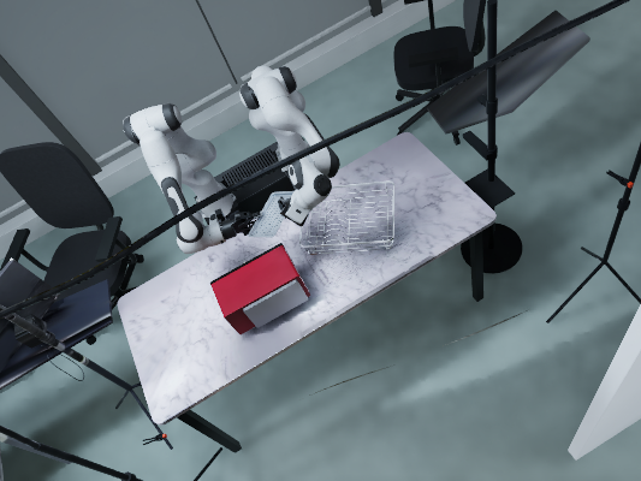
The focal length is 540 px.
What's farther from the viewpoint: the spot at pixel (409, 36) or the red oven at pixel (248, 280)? From the camera's viewpoint, the farther of the spot at pixel (409, 36) and the red oven at pixel (248, 280) is the spot at pixel (409, 36).
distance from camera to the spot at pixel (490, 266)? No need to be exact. The spot at pixel (490, 266) sits 9 feet from the camera.
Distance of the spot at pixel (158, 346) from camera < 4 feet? No
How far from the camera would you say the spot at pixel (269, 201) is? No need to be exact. Looking through the camera, the spot at pixel (269, 201) is about 7 feet away.
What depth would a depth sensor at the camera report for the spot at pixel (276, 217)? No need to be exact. The distance from the camera to the spot at pixel (276, 217) is 7 feet.
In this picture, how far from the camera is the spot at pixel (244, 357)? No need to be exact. In camera coordinates, the spot at pixel (244, 357) has a depth of 7 feet.
